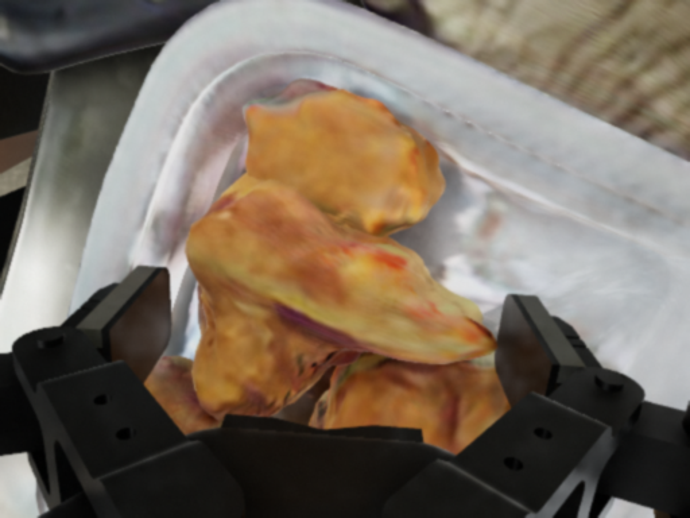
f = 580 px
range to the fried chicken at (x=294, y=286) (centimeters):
13
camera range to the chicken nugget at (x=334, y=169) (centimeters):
14
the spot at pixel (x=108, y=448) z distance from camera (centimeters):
7
